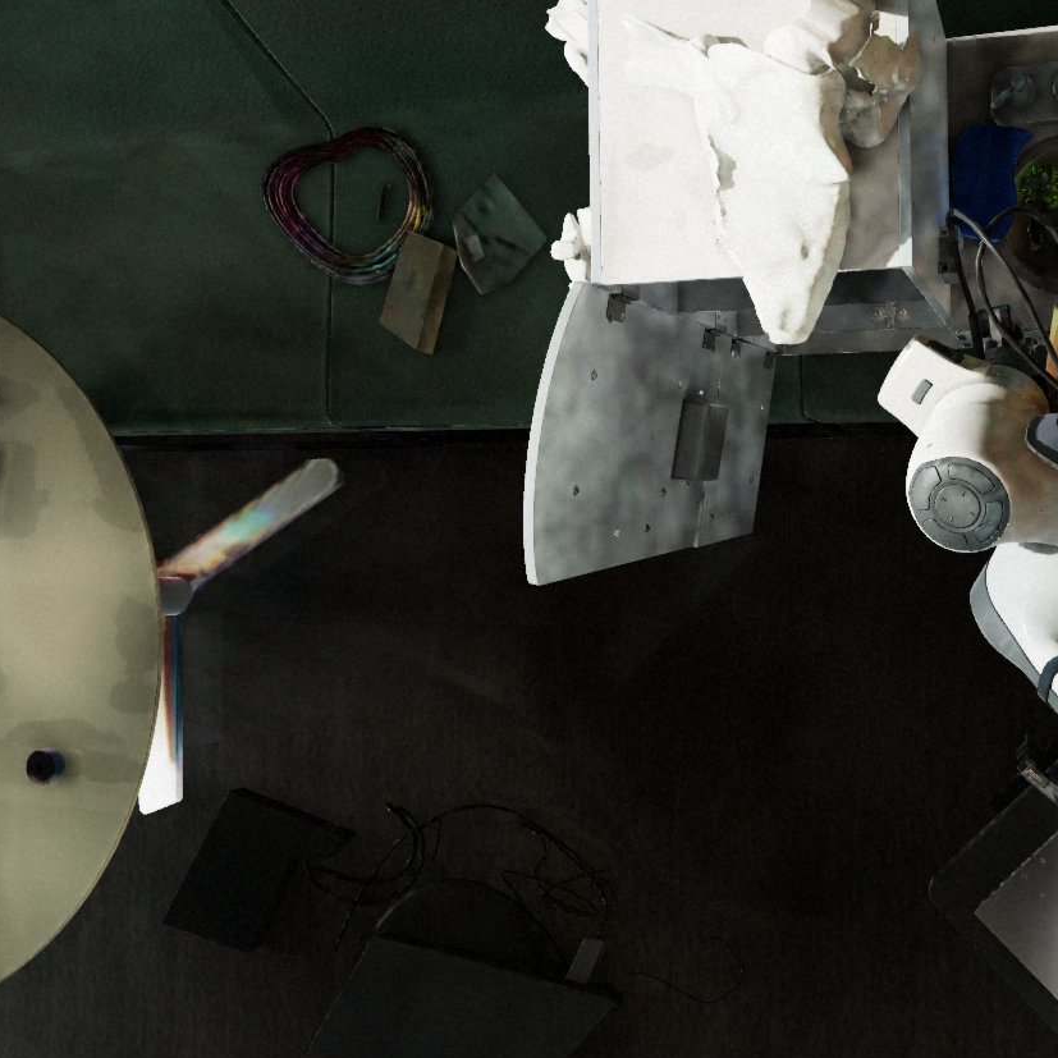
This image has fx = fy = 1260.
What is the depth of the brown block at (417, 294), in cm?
189.6
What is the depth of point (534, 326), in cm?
189.4
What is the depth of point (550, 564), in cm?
105.0
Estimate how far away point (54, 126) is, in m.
2.105
